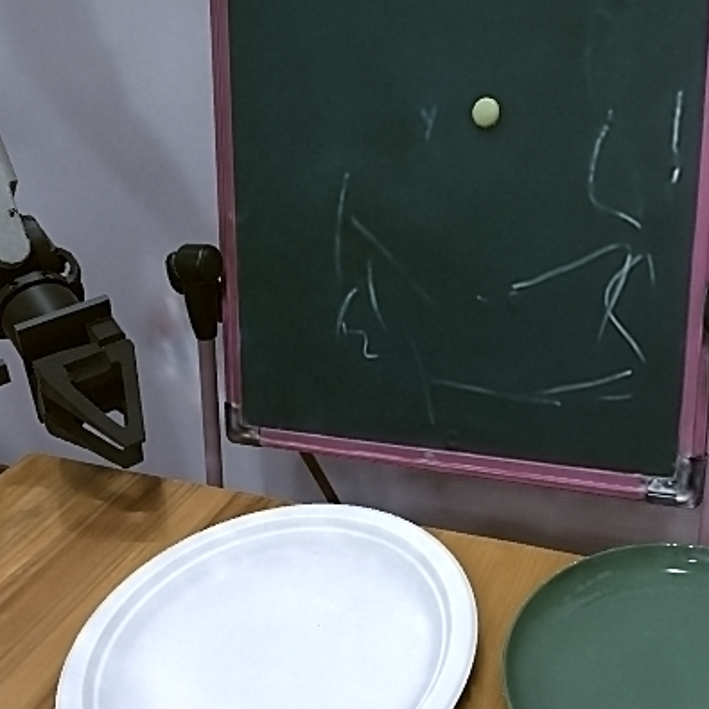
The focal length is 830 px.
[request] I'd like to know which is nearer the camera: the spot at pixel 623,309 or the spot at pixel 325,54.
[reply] The spot at pixel 623,309, it seems.
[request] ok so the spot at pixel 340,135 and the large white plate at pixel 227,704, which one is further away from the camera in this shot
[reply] The spot at pixel 340,135, by depth.
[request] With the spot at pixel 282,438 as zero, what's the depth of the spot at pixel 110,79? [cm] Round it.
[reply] It's 27 centimetres farther away.
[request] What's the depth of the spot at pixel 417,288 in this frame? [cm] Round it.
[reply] 83 centimetres from the camera.
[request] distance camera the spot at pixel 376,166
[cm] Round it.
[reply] Somewhere near 84 centimetres.
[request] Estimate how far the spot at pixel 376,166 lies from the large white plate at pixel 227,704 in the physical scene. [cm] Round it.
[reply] About 55 centimetres apart.
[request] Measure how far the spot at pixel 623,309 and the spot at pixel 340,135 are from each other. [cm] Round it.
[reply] Straight line: 33 centimetres.
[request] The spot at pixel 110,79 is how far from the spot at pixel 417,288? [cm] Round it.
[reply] roughly 63 centimetres
